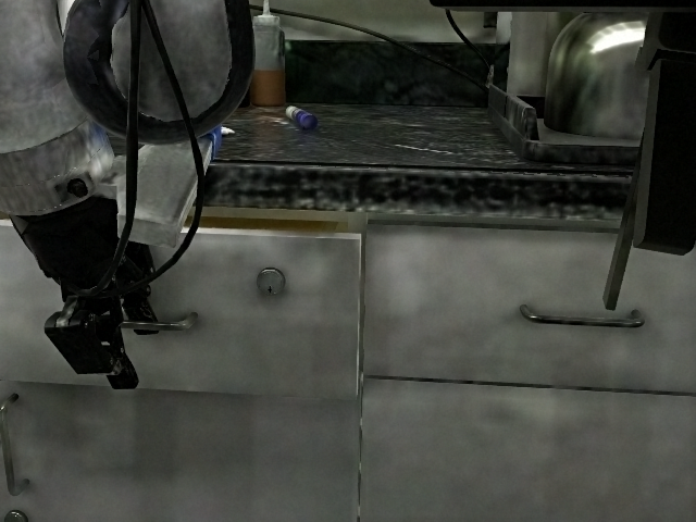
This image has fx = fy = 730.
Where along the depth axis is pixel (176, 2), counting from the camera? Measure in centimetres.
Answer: roughly 36.4 centimetres
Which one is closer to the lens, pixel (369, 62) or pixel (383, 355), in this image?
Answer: pixel (383, 355)
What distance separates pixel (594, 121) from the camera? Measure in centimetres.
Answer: roughly 70.7 centimetres
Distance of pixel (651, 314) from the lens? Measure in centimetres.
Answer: roughly 67.3 centimetres
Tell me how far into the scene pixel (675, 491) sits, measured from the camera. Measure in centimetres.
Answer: roughly 72.1 centimetres
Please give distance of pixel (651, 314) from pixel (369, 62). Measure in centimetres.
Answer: roughly 68.8 centimetres
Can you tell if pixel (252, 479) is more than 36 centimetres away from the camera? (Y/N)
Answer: Y
